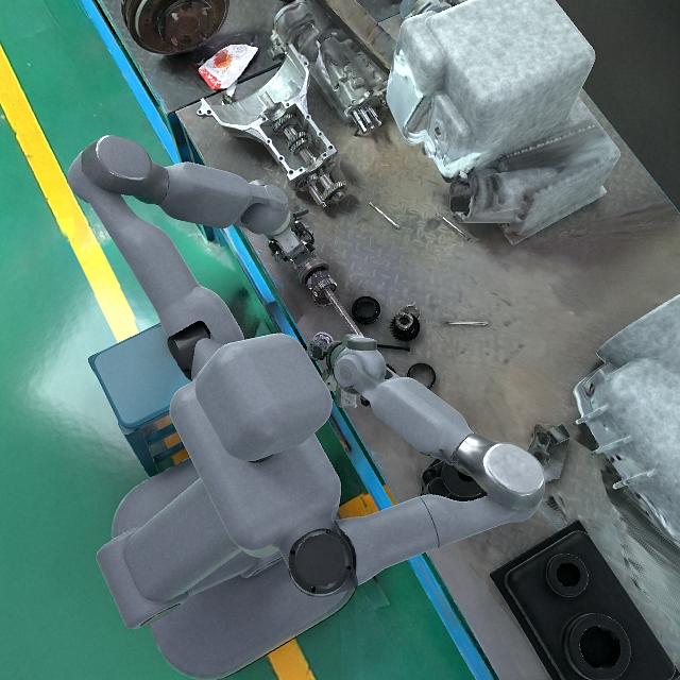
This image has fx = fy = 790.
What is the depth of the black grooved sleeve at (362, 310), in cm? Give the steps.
Actual size ≈ 6.6 cm
Opposite edges: (351, 310), (380, 310)
Apparent size = 380 - 351 = 29 px
Depth = focal length * actual size / apparent size = 790 * 6.6 / 29 = 179.8 cm
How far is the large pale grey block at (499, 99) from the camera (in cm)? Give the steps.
Actual size ≈ 41.1 cm
Opposite edges: (424, 141), (592, 48)
Apparent size = sqrt((592 - 424)^2 + (141 - 48)^2) = 192 px
Depth = focal length * actual size / apparent size = 790 * 41.1 / 192 = 169.1 cm
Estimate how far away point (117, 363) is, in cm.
211.0
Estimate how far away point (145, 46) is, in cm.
203.7
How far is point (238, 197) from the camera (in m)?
1.50
